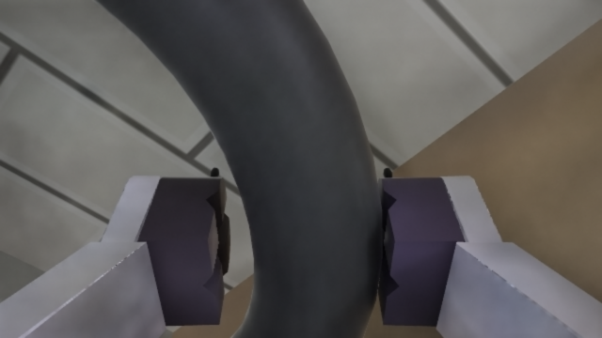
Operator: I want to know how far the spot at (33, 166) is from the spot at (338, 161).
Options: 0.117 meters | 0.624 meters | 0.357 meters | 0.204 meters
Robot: 0.117 meters
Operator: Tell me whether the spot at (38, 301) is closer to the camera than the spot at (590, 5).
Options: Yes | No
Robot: Yes
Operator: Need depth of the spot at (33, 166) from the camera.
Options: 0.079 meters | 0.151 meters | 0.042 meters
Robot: 0.151 meters
